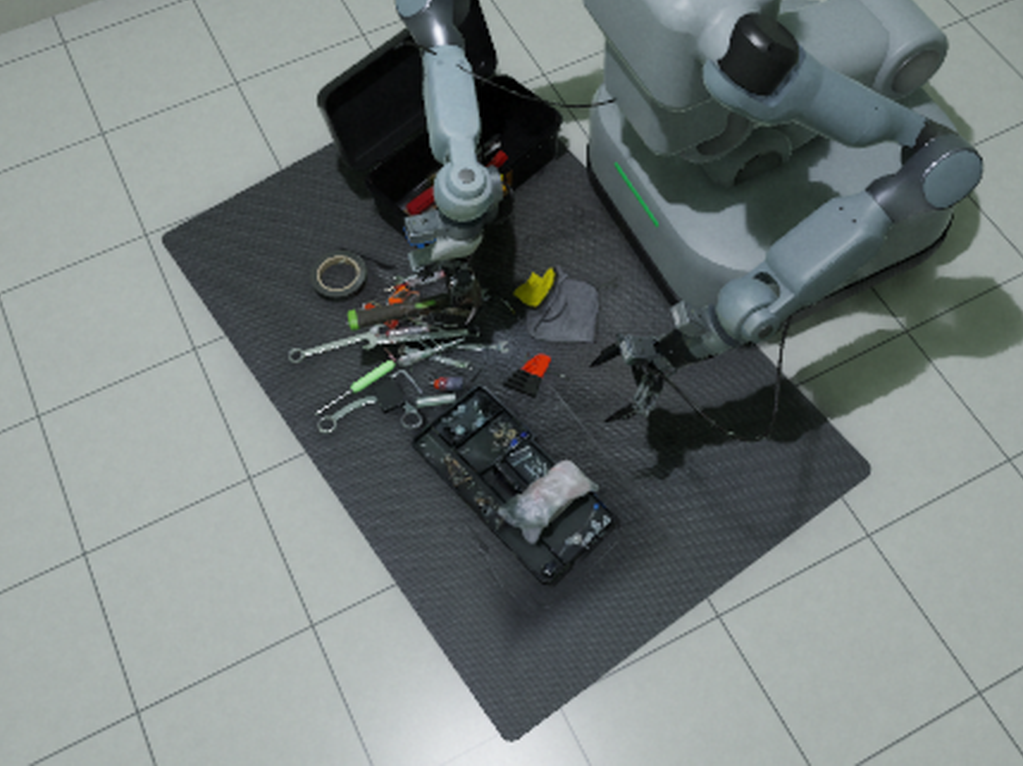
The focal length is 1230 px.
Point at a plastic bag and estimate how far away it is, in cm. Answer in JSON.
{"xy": [556, 487], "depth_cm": 208.9}
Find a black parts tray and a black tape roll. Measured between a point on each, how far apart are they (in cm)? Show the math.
Black parts tray: pixel (492, 435), depth ≈ 220.0 cm
Black tape roll: pixel (323, 266), depth ≈ 238.6 cm
Gap across the image ≈ 45.8 cm
Depth gap = 238.6 - 220.0 = 18.6 cm
Distance = sqrt(gap across the image^2 + depth gap^2) = sqrt(45.8^2 + 18.6^2) = 49.4 cm
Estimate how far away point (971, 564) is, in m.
2.06
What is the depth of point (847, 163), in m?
2.19
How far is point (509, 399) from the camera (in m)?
2.24
